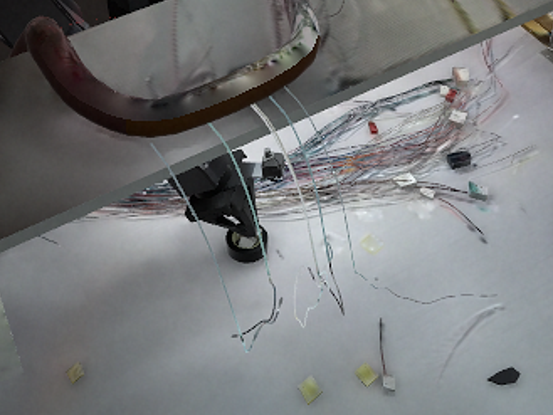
Q: what depth is pixel (276,189) at
In meters, please. No need to be exact.
A: 1.5 metres
Q: what depth is pixel (76,215) at
In meters, please. No need to be exact.
A: 1.0 metres
Q: what depth is pixel (380,404) at
In meters, please. No need to be exact.
A: 1.2 metres
Q: what depth is pixel (348,219) at
In meters, please. No need to be exact.
A: 1.4 metres
Q: what depth is pixel (7,31) at
In meters, please. No need to be exact.
A: 1.3 metres
